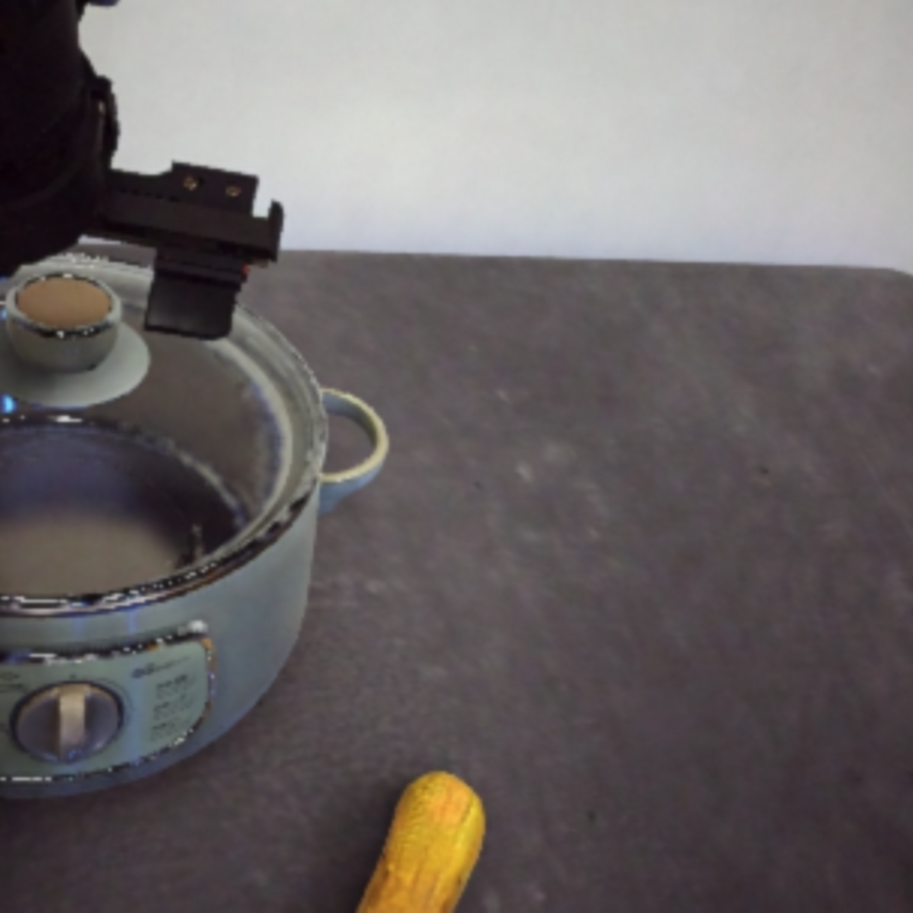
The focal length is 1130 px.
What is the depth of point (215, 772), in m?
0.522
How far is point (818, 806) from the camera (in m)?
0.572
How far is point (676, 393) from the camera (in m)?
0.844
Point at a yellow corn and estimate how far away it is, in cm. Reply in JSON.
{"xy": [417, 848], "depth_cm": 46.8}
